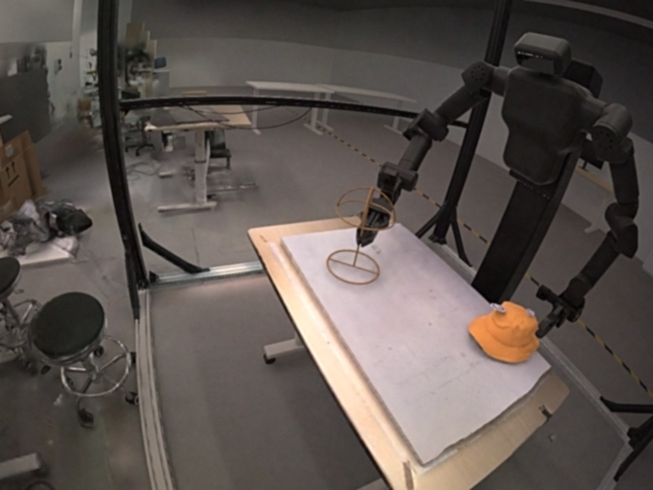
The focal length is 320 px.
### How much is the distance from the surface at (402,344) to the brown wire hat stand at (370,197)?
378 mm

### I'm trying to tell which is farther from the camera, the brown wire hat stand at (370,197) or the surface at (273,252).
the surface at (273,252)

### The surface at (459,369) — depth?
678 mm

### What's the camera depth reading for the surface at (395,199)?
1017 mm

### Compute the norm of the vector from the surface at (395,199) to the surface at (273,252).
427 mm

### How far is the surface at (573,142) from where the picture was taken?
656 mm

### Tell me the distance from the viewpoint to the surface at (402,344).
729 mm

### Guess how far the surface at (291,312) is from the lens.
802 mm

